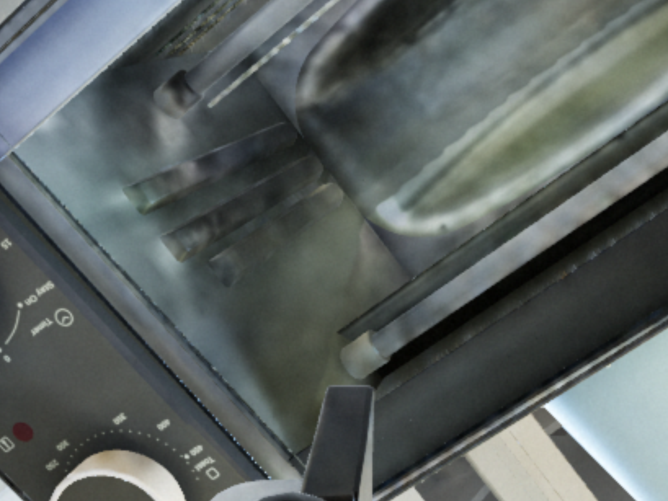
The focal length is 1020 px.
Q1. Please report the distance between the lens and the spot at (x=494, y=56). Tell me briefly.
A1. 49.7cm or so.

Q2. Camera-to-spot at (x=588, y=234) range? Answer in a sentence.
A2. Its depth is about 38.5cm.

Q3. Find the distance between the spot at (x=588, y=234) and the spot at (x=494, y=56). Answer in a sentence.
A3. It's about 14.5cm.

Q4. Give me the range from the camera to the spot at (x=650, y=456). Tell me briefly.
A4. Estimated at 33.0cm.

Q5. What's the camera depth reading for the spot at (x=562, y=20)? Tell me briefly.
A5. Looks like 48.4cm.

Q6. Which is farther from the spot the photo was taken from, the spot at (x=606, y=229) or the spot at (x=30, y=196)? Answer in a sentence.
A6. It would be the spot at (x=606, y=229).

